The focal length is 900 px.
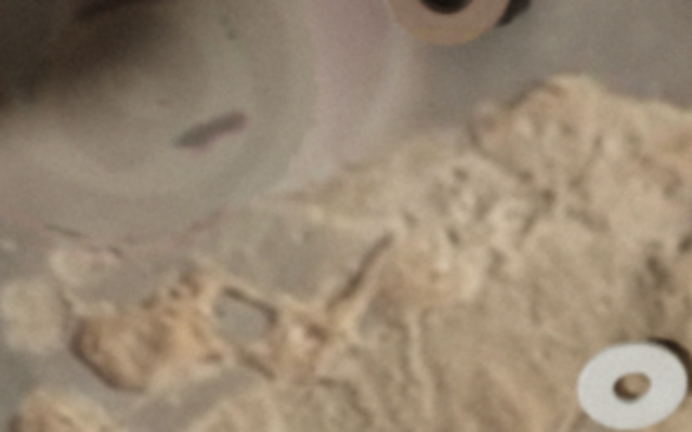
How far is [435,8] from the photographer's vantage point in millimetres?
167

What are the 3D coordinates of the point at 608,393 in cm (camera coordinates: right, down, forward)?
(6.2, 4.2, 20.9)

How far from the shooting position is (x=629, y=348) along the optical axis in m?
0.203

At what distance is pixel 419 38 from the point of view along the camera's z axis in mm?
168

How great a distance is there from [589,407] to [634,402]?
11 mm

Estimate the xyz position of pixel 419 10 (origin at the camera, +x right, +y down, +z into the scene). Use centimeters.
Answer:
(1.4, -3.8, 16.5)

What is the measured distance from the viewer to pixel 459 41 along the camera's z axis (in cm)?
16.7

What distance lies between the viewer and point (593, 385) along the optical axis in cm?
20.9

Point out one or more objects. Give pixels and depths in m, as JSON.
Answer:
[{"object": "white washer", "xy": [608, 402], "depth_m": 0.211}]

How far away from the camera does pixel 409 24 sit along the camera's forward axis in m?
0.167

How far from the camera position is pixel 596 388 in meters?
0.209

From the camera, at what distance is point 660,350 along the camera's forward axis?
0.664 ft
